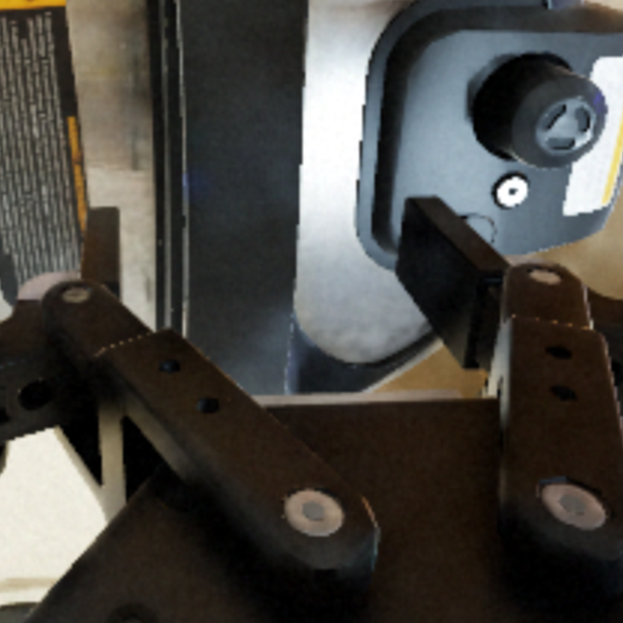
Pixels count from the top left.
(1) Which one is farther, camera-wise: pixel <217, 55> or pixel <307, 199>?
Solution: pixel <307, 199>
(2) Which one is farther, camera-wise: pixel <79, 289> or the steam valve at <543, 127>?
Solution: steam valve at <543, 127>
(3) Which one is farther, camera-wise: pixel <133, 226> or pixel <151, 366>?
Solution: pixel <133, 226>
(4) Which one is farther, camera-wise: pixel <136, 558> or pixel <145, 277>?
Solution: pixel <145, 277>
